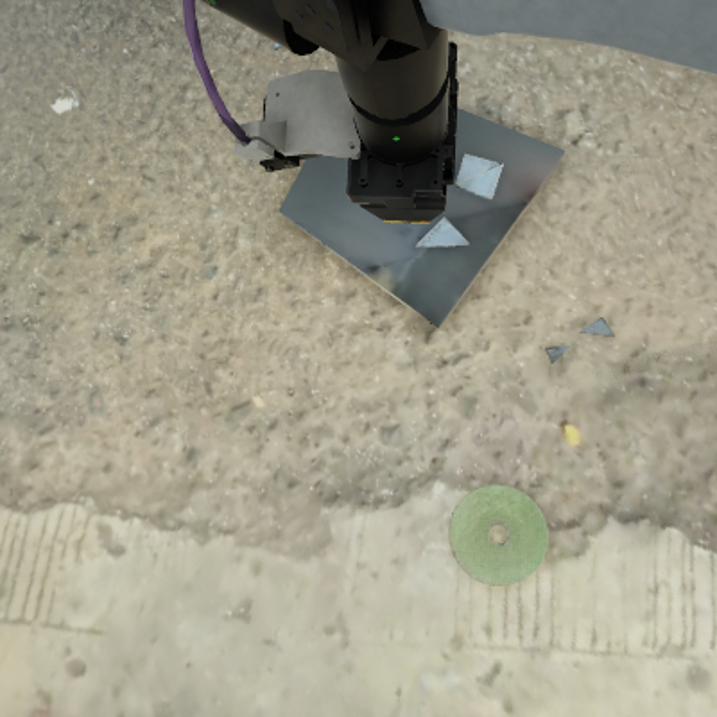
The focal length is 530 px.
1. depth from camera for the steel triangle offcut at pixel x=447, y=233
44.3 cm.
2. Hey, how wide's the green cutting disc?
8.0 cm.
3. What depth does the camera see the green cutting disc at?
43.7 cm.
